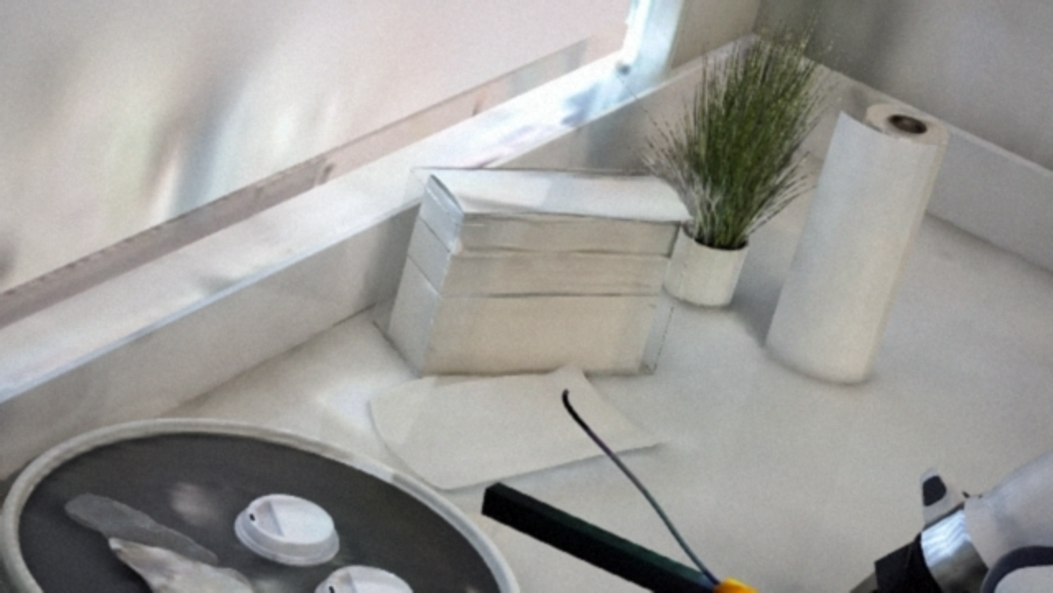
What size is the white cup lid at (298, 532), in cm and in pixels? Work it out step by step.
Actual span ≈ 9.1 cm
Edge pixels: (237, 517), (338, 542)
Span in the image = √((338 − 237)² + (542 − 517)²) = 104 px
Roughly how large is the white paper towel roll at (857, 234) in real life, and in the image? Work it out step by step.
Actual span ≈ 29.5 cm
Edge pixels: (811, 375), (901, 105)
Span in the image = √((901 − 811)² + (375 − 105)²) = 285 px
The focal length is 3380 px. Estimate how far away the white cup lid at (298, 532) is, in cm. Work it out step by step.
Depth = focal length × actual span / span in the image = 3380 × 9.1 / 104 = 295.8 cm
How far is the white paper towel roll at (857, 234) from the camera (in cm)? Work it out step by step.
Depth = focal length × actual span / span in the image = 3380 × 29.5 / 285 = 349.9 cm
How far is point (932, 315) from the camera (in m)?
3.703
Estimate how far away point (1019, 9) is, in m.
3.839
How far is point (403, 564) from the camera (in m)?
2.942
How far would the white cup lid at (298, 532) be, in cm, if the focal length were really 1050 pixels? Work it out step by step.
Depth = focal length × actual span / span in the image = 1050 × 9.1 / 104 = 91.9 cm
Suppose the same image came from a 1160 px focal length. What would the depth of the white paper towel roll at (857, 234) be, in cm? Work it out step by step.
Depth = focal length × actual span / span in the image = 1160 × 29.5 / 285 = 120.1 cm
